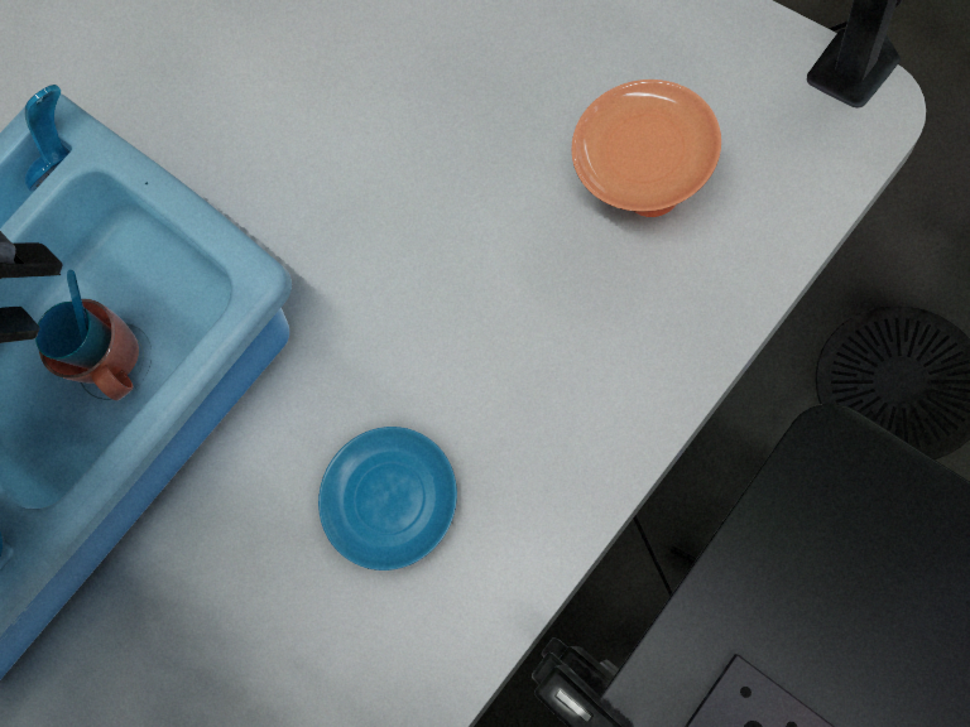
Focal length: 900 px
For my lab report, what is the width of the blue plate near (365, 502)?
=> 9.9 cm
Test: the orange dish width greater than 20 cm? (Y/N)
=> N
What is the depth value of the orange dish?
=> 61.3 cm
Please determine how far apart the blue utensil near (52, 144) and the blue plate near (365, 502) are.
=> 34.3 cm
